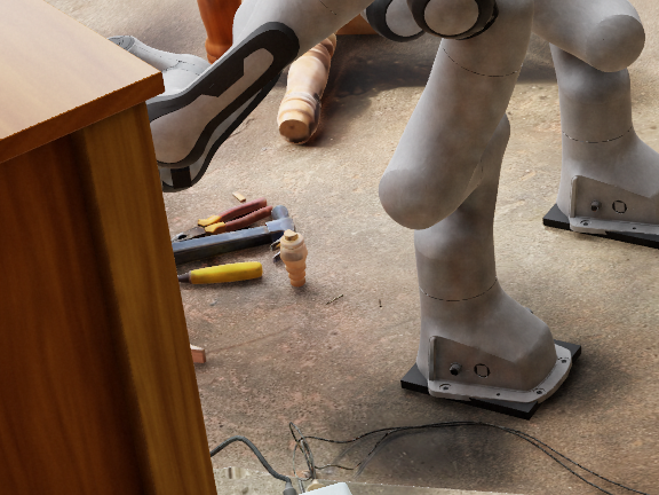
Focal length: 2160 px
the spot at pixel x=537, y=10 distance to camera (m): 3.16
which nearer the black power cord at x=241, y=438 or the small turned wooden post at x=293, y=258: black power cord
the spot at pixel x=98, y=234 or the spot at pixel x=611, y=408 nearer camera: spot at pixel x=98, y=234
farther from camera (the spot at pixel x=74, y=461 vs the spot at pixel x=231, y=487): spot at pixel x=231, y=487
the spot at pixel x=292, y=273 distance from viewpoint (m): 3.32
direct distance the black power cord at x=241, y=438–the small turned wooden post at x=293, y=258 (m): 0.58
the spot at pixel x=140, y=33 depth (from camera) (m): 4.15
